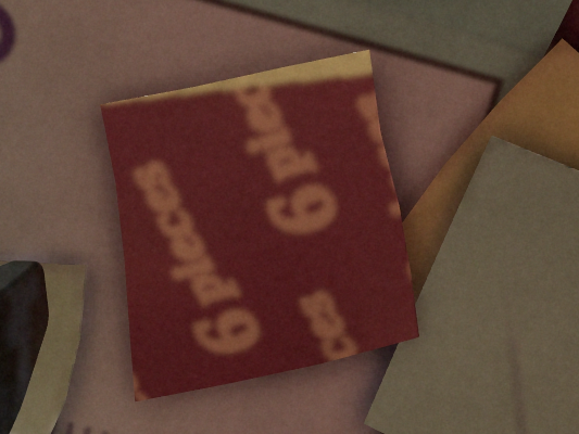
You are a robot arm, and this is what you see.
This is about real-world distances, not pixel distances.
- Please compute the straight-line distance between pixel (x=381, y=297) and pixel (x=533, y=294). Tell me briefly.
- About 4.0cm apart.
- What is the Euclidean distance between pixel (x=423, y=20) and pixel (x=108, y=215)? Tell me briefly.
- approx 9.7cm
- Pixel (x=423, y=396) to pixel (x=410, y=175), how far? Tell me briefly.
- Looks like 6.1cm.
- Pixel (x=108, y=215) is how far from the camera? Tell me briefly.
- Looks like 20.3cm.
